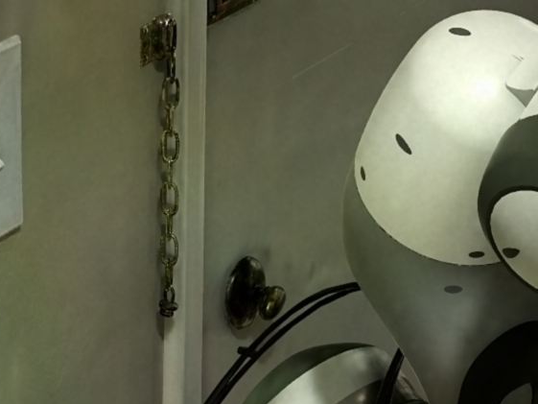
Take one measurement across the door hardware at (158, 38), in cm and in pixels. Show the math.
True size: about 3.1 cm
Opposite edges: (158, 15), (158, 61)
Size in pixels = 61 - 15 = 46 px
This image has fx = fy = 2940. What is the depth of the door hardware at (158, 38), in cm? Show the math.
Depth = focal length * true size / size in pixels = 2940 * 3.1 / 46 = 198.1 cm
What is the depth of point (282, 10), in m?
2.122
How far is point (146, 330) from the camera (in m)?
2.030
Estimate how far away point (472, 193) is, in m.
1.501
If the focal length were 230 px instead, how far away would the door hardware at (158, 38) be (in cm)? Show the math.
Depth = focal length * true size / size in pixels = 230 * 3.1 / 46 = 15.5 cm
